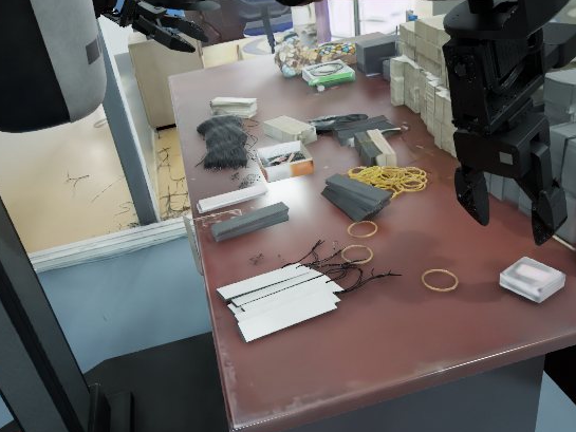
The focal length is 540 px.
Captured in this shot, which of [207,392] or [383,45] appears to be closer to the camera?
[207,392]

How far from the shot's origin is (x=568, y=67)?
2.660 feet

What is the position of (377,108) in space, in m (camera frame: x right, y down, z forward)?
(0.217, -0.261, 1.326)

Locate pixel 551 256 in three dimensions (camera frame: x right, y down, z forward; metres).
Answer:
(0.355, 0.054, 0.741)

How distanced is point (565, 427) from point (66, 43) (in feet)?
4.61

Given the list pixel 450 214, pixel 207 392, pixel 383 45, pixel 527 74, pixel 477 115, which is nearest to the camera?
pixel 477 115

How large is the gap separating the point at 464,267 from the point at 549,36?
1.009 ft

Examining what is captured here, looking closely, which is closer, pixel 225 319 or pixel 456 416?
pixel 225 319

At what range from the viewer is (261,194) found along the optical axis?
1011 mm

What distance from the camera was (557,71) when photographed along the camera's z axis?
2.559 feet

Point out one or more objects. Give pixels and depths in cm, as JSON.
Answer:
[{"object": "white tag", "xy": [317, 280], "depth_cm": 75.4}, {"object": "small translucent plastic box", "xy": [554, 289], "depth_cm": 67.0}, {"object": "grey card", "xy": [222, 226], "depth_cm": 89.3}]

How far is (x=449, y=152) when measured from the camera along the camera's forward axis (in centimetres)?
105.7

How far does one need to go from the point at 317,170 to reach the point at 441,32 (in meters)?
0.35

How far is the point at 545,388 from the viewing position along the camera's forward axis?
147.5 centimetres

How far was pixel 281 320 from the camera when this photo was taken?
2.278 ft

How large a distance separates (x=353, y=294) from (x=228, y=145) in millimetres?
590

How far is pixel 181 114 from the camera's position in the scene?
1.51m

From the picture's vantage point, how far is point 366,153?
1.05 metres
